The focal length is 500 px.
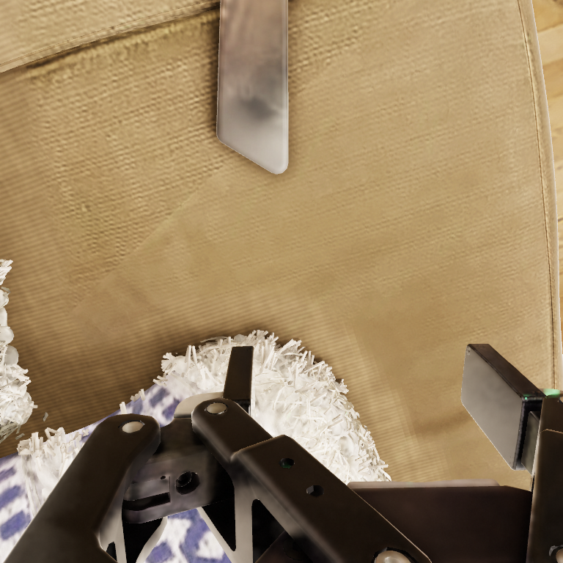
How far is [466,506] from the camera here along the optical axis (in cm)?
8.9

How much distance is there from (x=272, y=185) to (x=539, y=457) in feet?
0.983

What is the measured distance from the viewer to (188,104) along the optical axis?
34.7 cm

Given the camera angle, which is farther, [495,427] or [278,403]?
[278,403]

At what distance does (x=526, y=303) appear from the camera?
16.58 inches

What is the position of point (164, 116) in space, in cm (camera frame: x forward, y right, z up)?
(35.0, -8.2, 11.6)

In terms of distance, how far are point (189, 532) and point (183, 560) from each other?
0.017m

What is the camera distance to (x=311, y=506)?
79 millimetres

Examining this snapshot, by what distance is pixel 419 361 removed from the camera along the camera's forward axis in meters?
0.430

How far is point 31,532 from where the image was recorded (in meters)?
0.080

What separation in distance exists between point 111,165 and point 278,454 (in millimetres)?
319

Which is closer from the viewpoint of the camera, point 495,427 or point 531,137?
point 495,427

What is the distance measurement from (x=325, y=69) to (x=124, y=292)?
9.00 inches

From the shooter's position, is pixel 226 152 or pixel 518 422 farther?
pixel 226 152

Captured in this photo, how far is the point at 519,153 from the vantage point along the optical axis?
37.8cm

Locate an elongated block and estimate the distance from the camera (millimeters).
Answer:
(251, 81), 330 millimeters

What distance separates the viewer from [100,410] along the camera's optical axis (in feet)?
1.483

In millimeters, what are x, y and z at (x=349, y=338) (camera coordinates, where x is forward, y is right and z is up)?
(419, 57, -48)
